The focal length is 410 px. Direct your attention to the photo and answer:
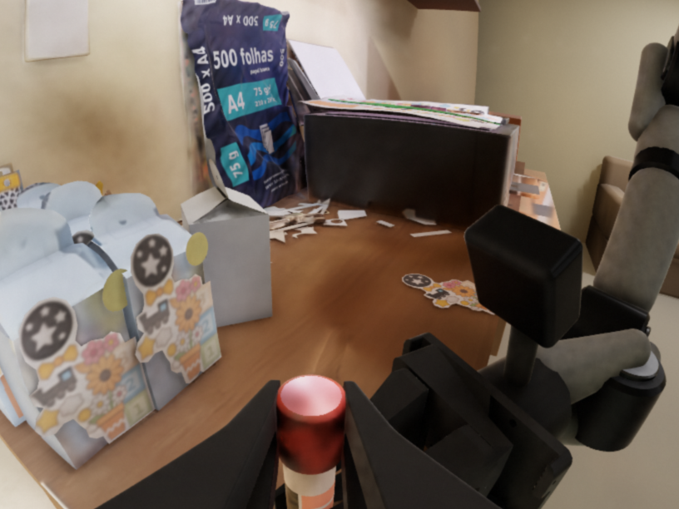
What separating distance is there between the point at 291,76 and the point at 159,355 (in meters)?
0.67

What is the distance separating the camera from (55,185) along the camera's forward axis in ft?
0.95

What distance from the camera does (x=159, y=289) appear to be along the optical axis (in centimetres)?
21.8

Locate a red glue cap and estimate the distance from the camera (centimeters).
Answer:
(321, 397), 9.8 centimeters

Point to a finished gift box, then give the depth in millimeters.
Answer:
(70, 313), 167 millimeters

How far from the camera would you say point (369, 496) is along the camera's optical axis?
0.06 meters

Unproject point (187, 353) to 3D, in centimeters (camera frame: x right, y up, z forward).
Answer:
(-9.9, -6.4, 25.0)

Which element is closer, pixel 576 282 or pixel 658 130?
pixel 576 282

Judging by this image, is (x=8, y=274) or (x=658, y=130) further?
(x=658, y=130)

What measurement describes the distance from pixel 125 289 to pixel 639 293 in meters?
0.33

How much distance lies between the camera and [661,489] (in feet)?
3.26

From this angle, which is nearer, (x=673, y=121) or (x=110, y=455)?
(x=110, y=455)

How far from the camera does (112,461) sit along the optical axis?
0.613 ft

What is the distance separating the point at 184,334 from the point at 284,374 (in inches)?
2.98

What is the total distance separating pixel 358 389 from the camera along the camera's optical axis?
3.94 inches

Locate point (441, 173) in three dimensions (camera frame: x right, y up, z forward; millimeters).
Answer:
(145, 116, 567)

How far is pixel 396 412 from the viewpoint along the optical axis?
0.519 feet

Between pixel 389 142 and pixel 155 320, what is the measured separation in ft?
1.49

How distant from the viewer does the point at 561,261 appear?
11.8 centimetres
